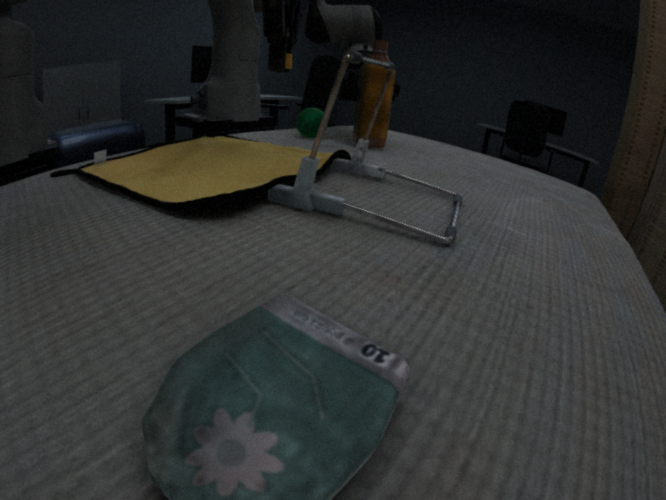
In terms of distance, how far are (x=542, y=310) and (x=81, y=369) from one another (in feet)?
0.80

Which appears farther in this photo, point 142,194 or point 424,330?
point 142,194

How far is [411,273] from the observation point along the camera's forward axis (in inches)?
7.75

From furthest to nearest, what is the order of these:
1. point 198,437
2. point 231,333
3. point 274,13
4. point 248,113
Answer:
point 248,113, point 274,13, point 231,333, point 198,437

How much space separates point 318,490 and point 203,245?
0.561ft

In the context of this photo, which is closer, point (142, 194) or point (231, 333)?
point (231, 333)

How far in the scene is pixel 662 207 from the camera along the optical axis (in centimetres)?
40.9

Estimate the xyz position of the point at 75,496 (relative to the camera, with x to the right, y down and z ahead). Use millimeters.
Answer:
(-78, 75, 56)

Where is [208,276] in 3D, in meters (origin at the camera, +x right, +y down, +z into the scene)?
(-0.069, 0.015, 0.170)

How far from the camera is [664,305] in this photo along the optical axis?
392 millimetres

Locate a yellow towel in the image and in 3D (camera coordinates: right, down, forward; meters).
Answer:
(146,170), at (-0.216, -0.092, 0.327)

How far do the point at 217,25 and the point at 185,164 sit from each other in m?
0.44

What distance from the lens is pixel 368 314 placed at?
0.16m

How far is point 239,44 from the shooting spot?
584 millimetres

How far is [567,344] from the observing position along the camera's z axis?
0.14 metres

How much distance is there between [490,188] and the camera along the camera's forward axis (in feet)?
1.41

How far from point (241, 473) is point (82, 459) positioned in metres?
0.06

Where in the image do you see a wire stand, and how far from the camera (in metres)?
(296, 195), 0.264 metres

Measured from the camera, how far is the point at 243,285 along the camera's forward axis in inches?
6.58
